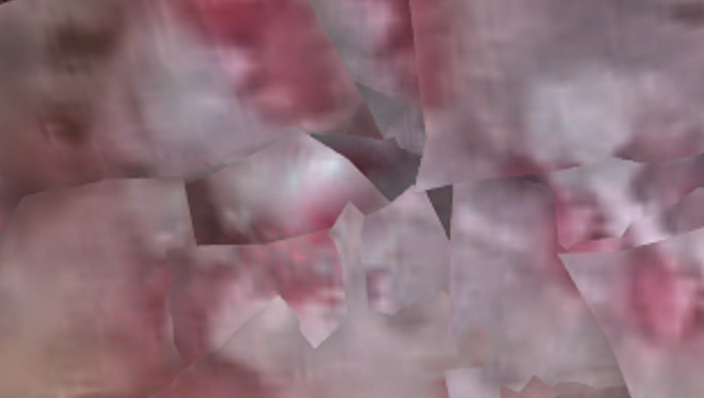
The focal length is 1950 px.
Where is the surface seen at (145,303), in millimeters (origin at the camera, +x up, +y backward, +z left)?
(-11, -204, 21)

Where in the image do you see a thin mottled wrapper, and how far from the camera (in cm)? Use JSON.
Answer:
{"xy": [216, 298], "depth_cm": 20.0}

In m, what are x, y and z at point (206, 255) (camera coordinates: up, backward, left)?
(-0.006, -0.201, 0.015)

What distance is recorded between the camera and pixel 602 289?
0.616ft

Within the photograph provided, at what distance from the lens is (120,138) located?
0.20 m

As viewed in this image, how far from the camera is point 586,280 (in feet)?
0.62

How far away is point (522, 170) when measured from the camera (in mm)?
185

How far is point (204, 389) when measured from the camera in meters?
0.20

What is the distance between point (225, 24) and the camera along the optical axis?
0.604 feet

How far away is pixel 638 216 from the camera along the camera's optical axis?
0.614ft

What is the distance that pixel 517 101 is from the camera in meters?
0.18
